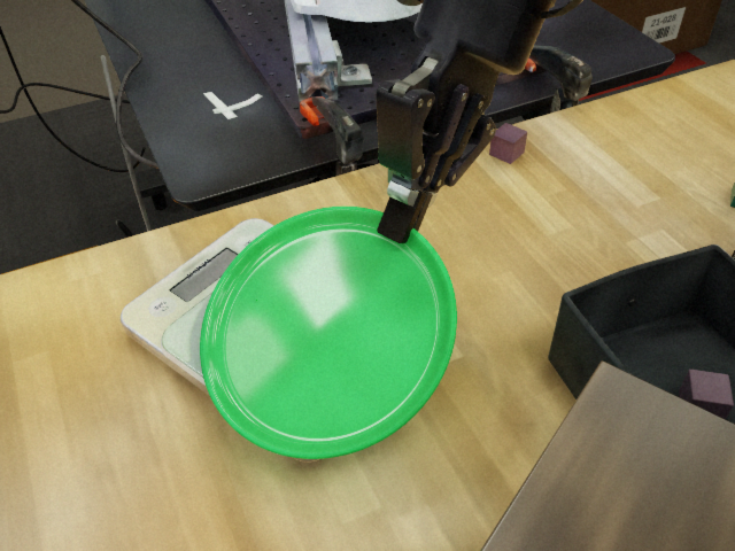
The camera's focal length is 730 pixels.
**The purple cube seen at x=511, y=145 closer than 130 cm to the lens?**
Yes.

**So how far away from us is the green plate seen at x=318, y=340 in this picture, in cm? Leave out the unit.**
47.4

**Along the viewing direction, how far away is the point at x=16, y=494, in cm? Leave out the unit.**
46.7

**The point at x=186, y=152 is less than 180 cm from camera, true?**
Yes.

**I'm wondering how far the point at x=186, y=152 is from the green plate seen at x=318, y=340. Give it in cm. Leave out the unit.**
33.8

